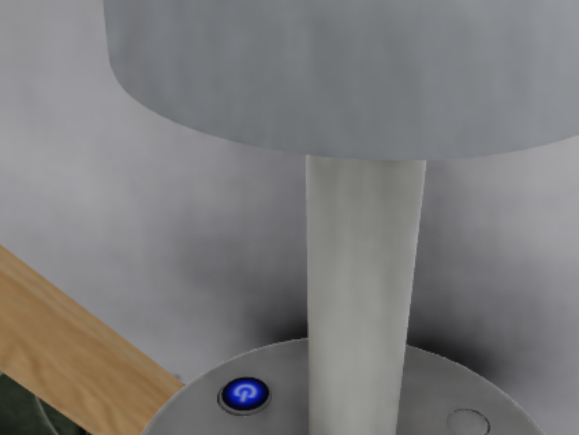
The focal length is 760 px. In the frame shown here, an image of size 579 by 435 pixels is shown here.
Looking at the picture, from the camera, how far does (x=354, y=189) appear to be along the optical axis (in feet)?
0.445

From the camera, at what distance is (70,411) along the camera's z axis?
0.356m

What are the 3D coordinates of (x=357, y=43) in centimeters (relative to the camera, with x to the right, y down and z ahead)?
(0.8, -2.0, 8.8)

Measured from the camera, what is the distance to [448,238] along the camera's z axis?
8.32 inches

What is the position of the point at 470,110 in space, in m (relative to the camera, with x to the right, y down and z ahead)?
(0.022, -0.013, 0.092)

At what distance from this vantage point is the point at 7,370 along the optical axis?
0.349 metres

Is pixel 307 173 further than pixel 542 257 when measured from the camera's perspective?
No

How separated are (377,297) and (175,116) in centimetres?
6.2

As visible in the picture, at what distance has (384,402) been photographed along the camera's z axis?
165 millimetres

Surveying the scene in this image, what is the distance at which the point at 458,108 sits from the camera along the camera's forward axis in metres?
0.092

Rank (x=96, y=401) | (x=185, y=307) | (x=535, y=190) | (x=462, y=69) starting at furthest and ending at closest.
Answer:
(x=96, y=401), (x=185, y=307), (x=535, y=190), (x=462, y=69)

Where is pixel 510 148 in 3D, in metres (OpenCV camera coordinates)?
(0.028, -0.009, 0.096)

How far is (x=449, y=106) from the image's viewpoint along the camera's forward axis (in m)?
0.091

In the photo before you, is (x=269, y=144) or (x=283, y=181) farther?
(x=283, y=181)

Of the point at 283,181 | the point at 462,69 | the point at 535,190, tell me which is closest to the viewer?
the point at 462,69

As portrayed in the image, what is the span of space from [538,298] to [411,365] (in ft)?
0.137

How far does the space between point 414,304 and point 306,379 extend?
0.040 meters

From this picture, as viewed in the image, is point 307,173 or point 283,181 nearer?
point 307,173

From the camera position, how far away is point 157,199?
0.232 m

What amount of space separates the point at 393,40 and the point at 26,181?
7.15 inches

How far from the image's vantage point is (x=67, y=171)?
0.772ft

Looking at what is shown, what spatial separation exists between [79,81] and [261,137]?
5.16 inches

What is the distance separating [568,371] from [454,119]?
0.533ft
